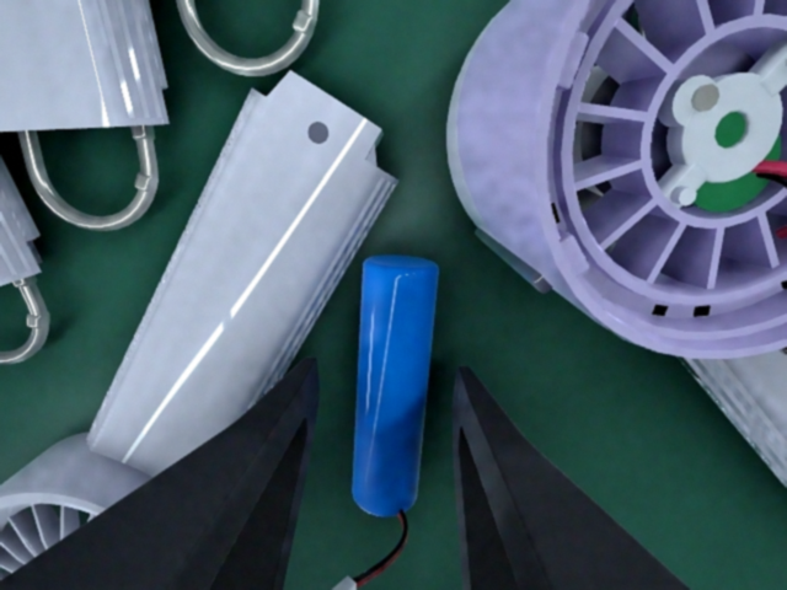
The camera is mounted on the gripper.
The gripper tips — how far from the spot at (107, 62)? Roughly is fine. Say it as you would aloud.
Nine centimetres.
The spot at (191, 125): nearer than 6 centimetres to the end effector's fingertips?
No.
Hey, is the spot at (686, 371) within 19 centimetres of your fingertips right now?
Yes.
